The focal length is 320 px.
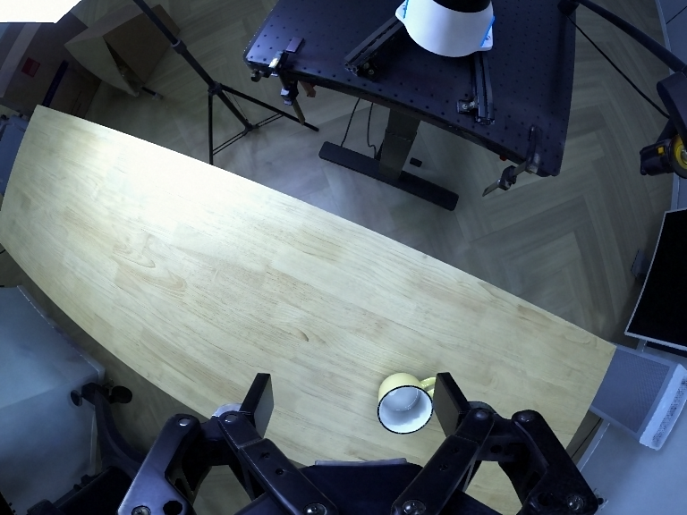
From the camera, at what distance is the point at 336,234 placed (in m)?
0.582

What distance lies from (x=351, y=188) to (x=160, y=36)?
1.411 meters

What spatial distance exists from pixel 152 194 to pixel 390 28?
60.8 cm

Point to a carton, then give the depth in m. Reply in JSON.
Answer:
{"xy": [137, 40], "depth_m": 1.109}

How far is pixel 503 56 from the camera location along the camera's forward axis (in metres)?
0.494

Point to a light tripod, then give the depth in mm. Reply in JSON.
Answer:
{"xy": [191, 61], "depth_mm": 713}

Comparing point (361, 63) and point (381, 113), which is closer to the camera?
point (361, 63)

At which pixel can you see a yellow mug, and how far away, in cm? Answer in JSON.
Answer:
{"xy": [397, 417], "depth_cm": 53.3}

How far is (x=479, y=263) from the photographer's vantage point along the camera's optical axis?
1242 millimetres

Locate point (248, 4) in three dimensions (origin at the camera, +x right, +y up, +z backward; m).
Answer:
(-0.543, 1.439, -1.337)

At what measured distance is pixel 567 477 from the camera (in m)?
0.064

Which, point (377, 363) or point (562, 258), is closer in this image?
point (377, 363)

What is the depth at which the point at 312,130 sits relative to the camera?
1294 millimetres

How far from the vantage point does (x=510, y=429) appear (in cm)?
10.2

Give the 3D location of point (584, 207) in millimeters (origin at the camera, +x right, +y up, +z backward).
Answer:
(1176, 242, -1215)

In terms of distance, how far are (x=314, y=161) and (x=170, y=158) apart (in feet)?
2.480

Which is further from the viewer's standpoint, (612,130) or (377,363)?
(612,130)

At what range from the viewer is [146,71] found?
1.308 meters

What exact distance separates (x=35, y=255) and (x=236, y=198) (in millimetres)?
734

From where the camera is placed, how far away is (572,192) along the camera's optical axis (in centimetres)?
122.0
